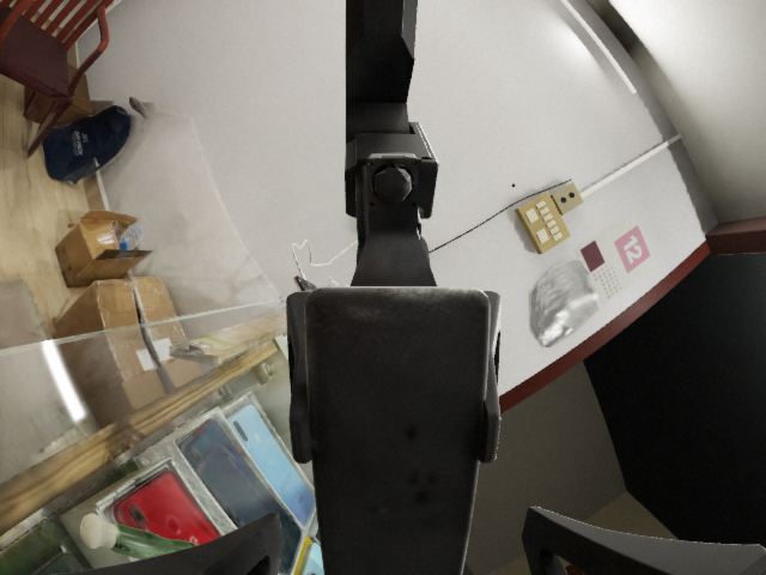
**Question:** Relative to my fingertips, how far to the side is the point at x=378, y=230? Tell me briefly.
**Answer:** Looks like 0.9 cm to the left.

**Question:** How far the fingers are from the point at x=399, y=280? Tell me briefly.
**Answer:** Looks like 12.1 cm.

**Question:** how far is the hand from the point at x=178, y=546 at the finger tips
Tell me briefly.
**Answer:** 11.4 cm away.

**Question:** Based on the wrist camera, what up or down move of the end effector aligns it with the point at x=378, y=230? Tell me briefly.
**Answer:** Approximately 10.2 cm up.

**Question:** How much approach distance remains between the fingertips and the point at x=378, y=230? Tell me briefly.
**Answer:** The point at x=378, y=230: 9.3 cm.

